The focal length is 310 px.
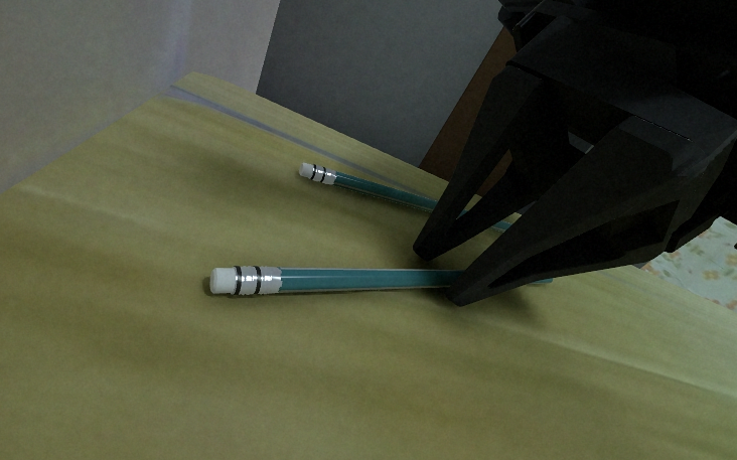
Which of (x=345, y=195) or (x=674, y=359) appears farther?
(x=674, y=359)

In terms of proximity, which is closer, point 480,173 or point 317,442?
point 317,442

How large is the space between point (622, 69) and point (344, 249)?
10.7cm

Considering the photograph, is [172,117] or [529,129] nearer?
[529,129]

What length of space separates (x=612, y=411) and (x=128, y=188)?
19.1 centimetres

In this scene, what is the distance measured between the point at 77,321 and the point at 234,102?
0.527ft

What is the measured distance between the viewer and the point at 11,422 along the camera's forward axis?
0.049 m

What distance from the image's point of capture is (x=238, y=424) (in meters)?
0.062

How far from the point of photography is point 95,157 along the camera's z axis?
0.101 meters

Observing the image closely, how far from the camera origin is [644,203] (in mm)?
85

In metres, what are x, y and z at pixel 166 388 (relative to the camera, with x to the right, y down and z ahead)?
(-0.040, 0.031, 0.061)

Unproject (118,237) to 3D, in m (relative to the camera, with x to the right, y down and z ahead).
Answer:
(-0.067, 0.002, 0.083)

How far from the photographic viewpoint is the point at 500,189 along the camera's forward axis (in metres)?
0.149

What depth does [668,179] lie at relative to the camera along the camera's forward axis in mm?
76

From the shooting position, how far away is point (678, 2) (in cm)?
8.3

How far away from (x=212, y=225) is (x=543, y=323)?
0.150m

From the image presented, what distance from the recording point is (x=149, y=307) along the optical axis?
7.2 cm
